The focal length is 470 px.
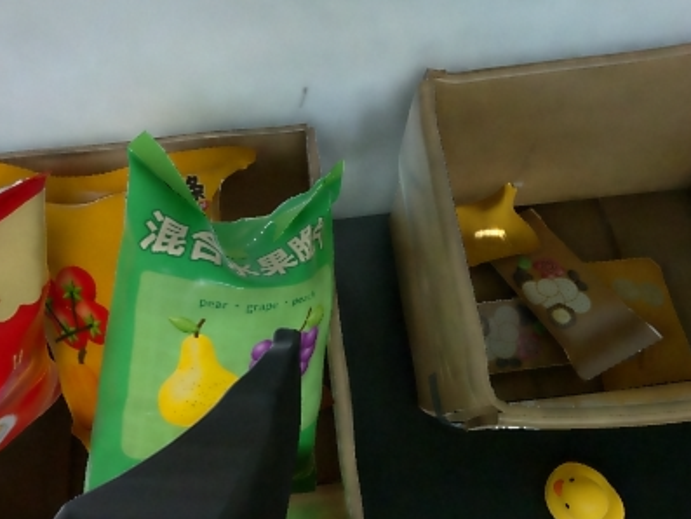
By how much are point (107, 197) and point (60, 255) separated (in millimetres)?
39

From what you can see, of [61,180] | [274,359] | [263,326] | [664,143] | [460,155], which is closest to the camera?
[274,359]

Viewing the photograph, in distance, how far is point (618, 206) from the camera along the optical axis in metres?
0.414

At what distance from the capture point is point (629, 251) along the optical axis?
40.1cm

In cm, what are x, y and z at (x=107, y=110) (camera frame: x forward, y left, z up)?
(24.6, 12.6, 7.9)

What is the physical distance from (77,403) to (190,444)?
0.875ft

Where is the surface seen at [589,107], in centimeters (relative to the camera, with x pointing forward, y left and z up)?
(28.2, -14.3, 9.0)

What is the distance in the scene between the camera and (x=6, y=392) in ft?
0.703

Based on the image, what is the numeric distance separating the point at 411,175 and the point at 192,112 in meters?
0.128

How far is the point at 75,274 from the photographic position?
24.2 centimetres

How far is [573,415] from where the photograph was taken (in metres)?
0.191

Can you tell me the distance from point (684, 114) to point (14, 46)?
37.7 centimetres

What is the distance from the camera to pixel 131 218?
175mm

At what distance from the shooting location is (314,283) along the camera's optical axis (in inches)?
8.05

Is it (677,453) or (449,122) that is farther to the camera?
(677,453)

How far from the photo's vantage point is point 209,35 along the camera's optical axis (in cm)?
20.9

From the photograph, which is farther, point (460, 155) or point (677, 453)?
point (677, 453)
